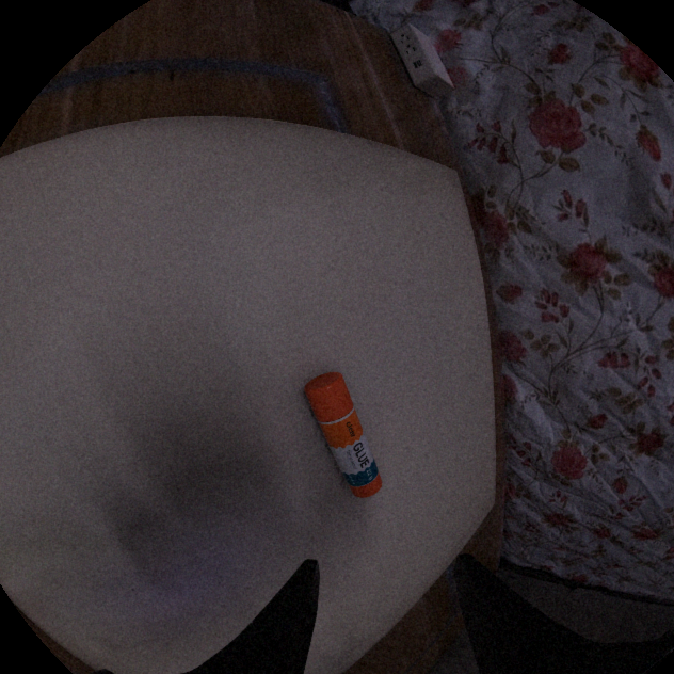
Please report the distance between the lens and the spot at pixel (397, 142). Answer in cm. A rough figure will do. Around 30 cm.
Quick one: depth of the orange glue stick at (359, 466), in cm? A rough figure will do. The camera is 20 cm from the orange glue stick at (359, 466).
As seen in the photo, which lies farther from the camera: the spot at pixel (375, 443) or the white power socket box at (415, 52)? The white power socket box at (415, 52), I'd say.
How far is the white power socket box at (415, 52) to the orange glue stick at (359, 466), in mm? Around 578 mm, point to point.
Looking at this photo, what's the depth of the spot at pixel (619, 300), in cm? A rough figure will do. I'd estimate 27 cm.
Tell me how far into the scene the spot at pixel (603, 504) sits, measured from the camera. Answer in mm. It's roughly 346 mm from the lens.
